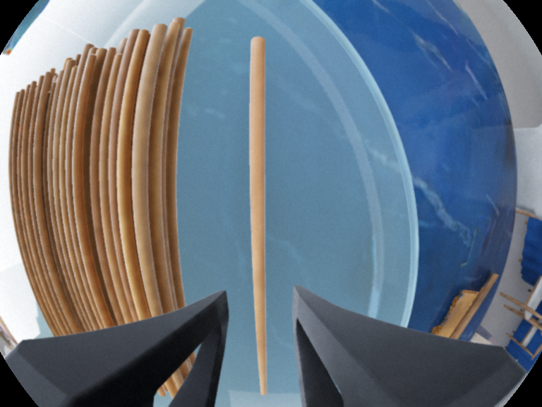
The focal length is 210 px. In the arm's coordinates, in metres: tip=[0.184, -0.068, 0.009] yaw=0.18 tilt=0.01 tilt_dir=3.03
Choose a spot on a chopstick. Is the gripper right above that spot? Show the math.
Chopstick: at (255, 126)
Going straight down, the gripper lands at: (262, 274)
Gap right in the image ≈ -0.003 m
Gap up in the image ≈ 0.073 m
Image right, in the arm's axes = (cos(yaw), sin(yaw)) = (cos(0.18), sin(0.18)) = (0.984, 0.179)
Image up, in the arm's axes = (-sin(yaw), cos(yaw)) = (-0.179, 0.984)
Move = gap right × image right + gap up × image up = -0.003 × (0.984, 0.179) + 0.073 × (-0.179, 0.984) = (-0.016, 0.071) m
Goal = tip + move = (0.184, -0.068) + (-0.016, 0.071) = (0.168, 0.003) m
Length of the move = √((-0.016)² + 0.071²) = 0.073 m
Lined up (within 0.02 m)? 0.073 ≥ 0.02, so no
